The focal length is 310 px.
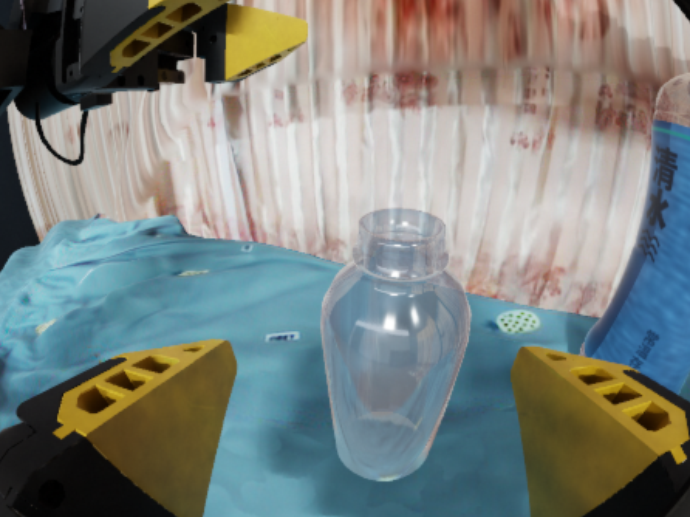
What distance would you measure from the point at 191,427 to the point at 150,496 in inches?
0.95

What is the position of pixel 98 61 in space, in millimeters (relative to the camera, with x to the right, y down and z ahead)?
(-85, -67, 66)

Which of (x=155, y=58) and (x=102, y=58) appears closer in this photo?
(x=102, y=58)

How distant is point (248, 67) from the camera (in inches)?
6.70

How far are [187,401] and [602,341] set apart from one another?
214 mm

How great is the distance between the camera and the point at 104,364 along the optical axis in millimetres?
63

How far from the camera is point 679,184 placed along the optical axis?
3.08 inches

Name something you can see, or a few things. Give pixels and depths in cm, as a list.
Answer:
- small clear plastic bottle (370, 355): 8.1 cm

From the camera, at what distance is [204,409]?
0.077 meters

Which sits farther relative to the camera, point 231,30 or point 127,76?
point 231,30

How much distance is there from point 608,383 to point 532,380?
0.025 meters

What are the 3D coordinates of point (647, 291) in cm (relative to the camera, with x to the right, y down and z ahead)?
(15.9, 1.7, 10.5)

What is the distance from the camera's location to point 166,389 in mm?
61

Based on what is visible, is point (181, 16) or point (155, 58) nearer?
point (181, 16)

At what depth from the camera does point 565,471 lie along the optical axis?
0.161 ft

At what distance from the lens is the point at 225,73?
17.2 centimetres

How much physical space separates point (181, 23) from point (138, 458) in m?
0.132

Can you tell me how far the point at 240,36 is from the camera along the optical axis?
0.160 metres
